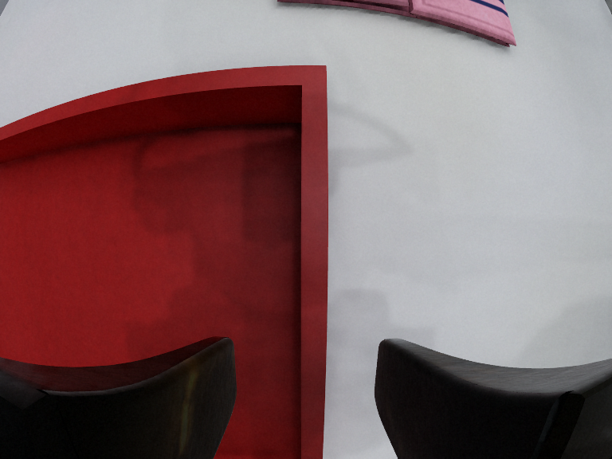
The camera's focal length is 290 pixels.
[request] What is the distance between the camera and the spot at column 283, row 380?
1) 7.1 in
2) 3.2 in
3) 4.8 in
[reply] 3
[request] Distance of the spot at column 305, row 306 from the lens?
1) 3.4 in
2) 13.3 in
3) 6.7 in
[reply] 1
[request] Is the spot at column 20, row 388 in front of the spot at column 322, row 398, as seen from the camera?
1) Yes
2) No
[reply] 1
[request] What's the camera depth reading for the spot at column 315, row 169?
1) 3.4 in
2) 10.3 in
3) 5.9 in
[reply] 1
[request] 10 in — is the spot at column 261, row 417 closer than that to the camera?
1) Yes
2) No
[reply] 1
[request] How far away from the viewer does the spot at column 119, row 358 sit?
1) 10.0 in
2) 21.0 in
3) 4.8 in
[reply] 3
